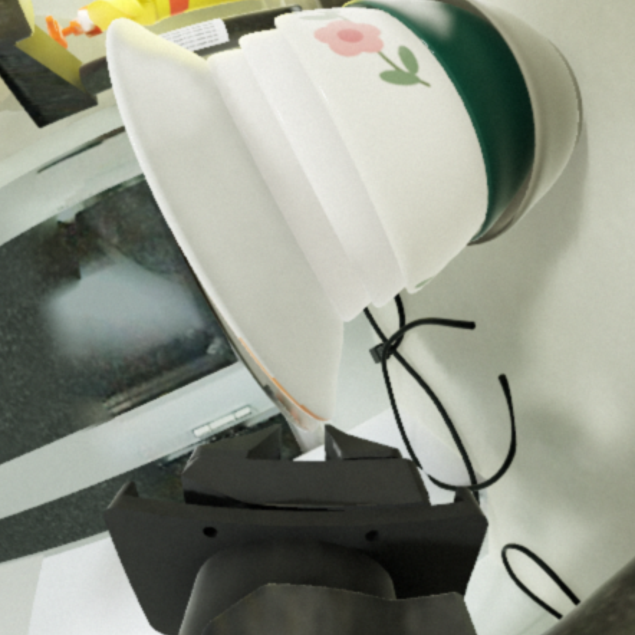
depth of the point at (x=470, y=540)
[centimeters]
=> 8.5 centimeters
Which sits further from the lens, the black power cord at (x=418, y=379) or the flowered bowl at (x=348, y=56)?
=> the black power cord
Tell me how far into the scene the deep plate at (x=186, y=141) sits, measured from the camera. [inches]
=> 3.2 inches
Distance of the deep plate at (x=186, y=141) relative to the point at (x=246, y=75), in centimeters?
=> 3.9 centimeters
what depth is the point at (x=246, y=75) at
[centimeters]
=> 10.1 centimeters
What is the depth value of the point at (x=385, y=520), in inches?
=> 3.3 inches
